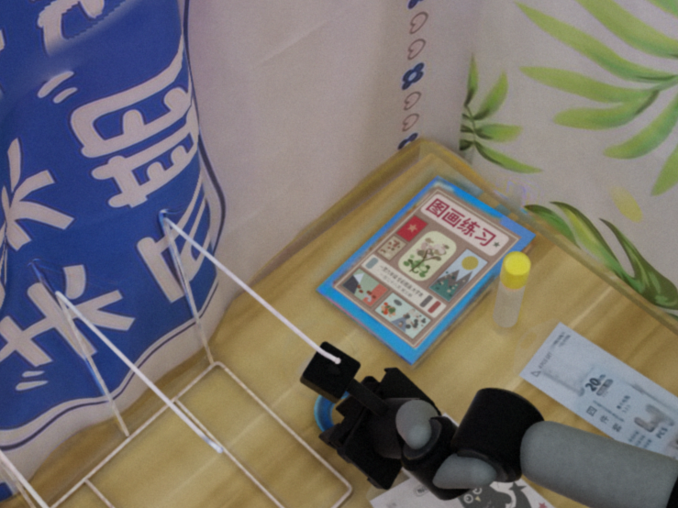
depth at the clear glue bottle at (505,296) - 1155 millimetres
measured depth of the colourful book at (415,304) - 1224 millimetres
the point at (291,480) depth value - 1127 millimetres
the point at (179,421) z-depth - 1159 millimetres
